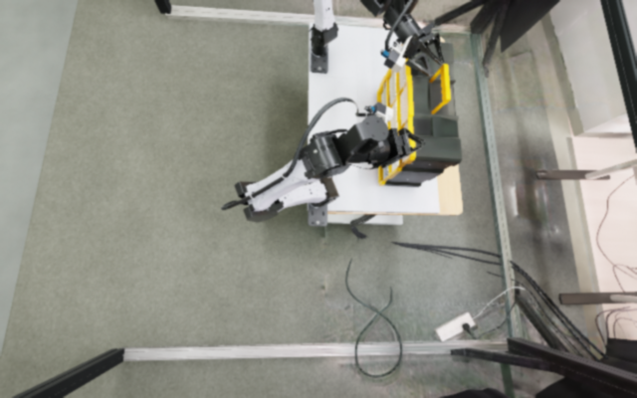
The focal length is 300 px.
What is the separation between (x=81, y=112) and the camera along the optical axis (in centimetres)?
171.1

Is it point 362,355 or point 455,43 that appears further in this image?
point 455,43

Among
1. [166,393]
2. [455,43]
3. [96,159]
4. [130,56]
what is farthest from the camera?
[455,43]

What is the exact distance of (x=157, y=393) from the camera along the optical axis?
4.784 ft

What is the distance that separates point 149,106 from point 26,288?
3.688 ft

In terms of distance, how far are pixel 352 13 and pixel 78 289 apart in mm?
2317

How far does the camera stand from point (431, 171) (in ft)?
3.07

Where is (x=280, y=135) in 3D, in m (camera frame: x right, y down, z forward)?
(-0.231, -0.381, 1.803)

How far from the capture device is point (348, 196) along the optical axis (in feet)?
3.64

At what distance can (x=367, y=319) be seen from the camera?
162.9 centimetres

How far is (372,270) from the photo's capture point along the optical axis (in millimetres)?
1689

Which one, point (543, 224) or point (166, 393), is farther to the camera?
point (543, 224)

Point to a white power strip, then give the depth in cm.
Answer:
[455, 326], 164.1 cm

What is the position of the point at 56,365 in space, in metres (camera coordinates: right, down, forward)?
(-1.262, 0.802, 1.440)

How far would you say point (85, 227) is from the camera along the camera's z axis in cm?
158.4

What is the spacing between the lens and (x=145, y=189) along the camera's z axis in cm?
165.7

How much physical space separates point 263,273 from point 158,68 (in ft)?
4.55

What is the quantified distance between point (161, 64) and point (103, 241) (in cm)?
108.9
